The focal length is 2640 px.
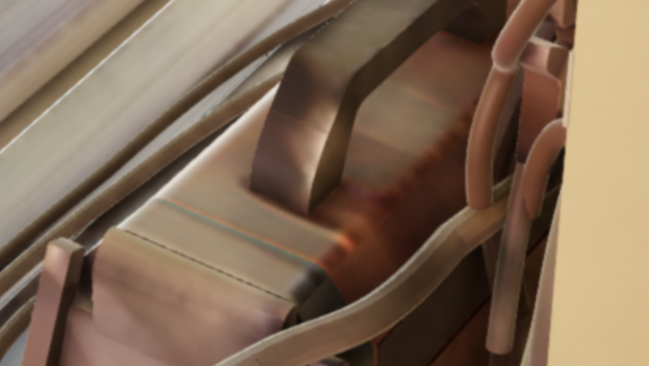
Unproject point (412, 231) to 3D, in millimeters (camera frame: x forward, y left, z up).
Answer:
(946, -31, -17)

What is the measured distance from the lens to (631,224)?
67.7 centimetres

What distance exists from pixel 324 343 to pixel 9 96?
469 mm

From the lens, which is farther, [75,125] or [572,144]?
[75,125]

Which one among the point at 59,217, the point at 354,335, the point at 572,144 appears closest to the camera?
the point at 572,144

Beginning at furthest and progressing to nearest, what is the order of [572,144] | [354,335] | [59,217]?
1. [59,217]
2. [354,335]
3. [572,144]

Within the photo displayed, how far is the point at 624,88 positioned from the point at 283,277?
273 millimetres

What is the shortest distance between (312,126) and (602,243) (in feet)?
0.836

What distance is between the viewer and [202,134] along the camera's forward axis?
3.995ft

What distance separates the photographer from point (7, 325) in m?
1.088

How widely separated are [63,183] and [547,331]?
48.6 centimetres

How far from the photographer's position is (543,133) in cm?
90.7

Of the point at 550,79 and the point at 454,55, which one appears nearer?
the point at 550,79

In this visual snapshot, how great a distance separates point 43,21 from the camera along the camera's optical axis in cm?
133.3

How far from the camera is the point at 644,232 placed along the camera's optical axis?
2.217 ft

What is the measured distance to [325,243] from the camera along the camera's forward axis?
3.020 feet

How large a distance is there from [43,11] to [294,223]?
44.4 cm

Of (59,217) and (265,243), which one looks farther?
(59,217)

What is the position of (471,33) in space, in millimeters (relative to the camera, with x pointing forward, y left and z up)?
(1019, -57, 58)

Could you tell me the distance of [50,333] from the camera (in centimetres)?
93.8

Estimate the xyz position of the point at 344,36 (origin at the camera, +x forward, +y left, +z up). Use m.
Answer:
(0.944, -0.007, 0.053)

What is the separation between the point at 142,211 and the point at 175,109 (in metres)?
0.303

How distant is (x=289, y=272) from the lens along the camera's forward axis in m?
0.906
